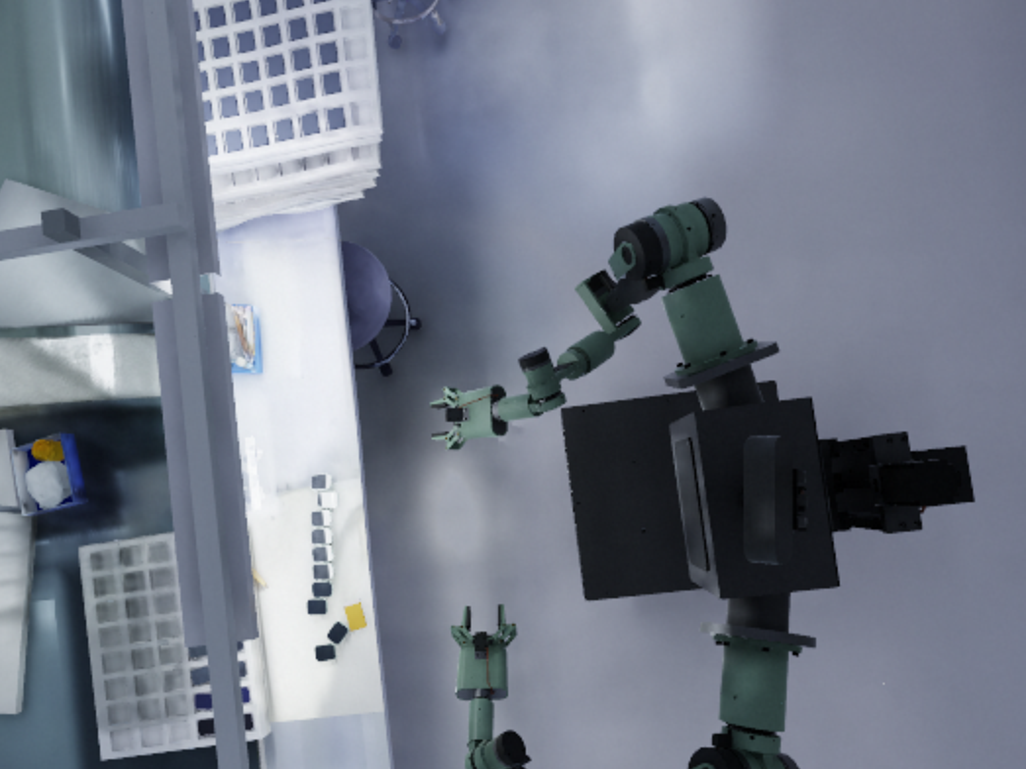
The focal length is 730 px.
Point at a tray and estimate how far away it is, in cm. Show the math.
Position in the image: (152, 715)
Edge pixels: (135, 537), (159, 753)
Size in pixels = √((159 - 135)² + (753 - 537)²) = 217 px
Real size ≈ 46.8 cm
Distance = focal length · real size / size in pixels = 730 · 46.8 / 217 = 157.4 cm
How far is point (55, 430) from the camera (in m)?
1.71
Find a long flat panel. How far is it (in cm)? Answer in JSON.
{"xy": [97, 358], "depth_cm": 168.9}
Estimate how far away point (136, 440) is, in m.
1.69
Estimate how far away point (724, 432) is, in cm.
104.3
